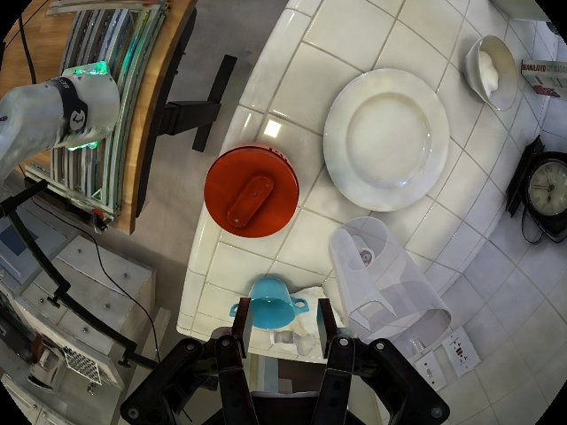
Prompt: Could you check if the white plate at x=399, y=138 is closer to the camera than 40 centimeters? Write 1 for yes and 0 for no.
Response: 1

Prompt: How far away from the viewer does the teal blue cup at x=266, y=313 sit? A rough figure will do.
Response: Somewhere near 42 centimeters.

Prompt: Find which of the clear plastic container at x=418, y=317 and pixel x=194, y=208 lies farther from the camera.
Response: Pixel x=194, y=208, I'd say.

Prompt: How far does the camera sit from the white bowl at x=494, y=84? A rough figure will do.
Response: I'd say 22 centimeters.

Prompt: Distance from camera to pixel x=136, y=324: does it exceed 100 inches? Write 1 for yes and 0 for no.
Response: 0

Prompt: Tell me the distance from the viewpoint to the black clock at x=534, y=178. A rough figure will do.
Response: It's roughly 27 centimeters from the lens.

